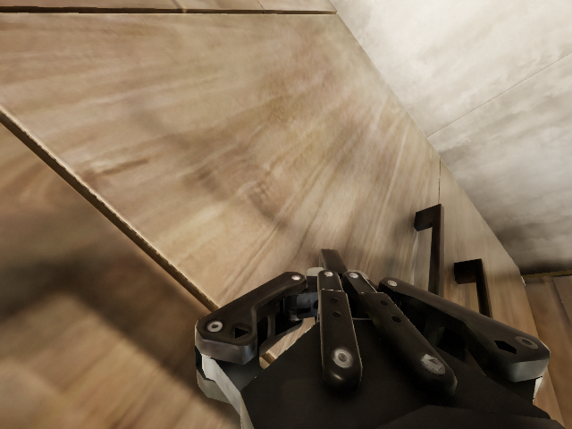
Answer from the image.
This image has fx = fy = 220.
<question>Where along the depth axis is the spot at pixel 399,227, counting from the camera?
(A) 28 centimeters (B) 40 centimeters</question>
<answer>A</answer>
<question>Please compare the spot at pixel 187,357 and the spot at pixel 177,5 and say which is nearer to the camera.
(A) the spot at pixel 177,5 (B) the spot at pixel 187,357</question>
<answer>B</answer>
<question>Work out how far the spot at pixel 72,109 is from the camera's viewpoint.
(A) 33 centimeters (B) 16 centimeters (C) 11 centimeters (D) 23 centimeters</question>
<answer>C</answer>
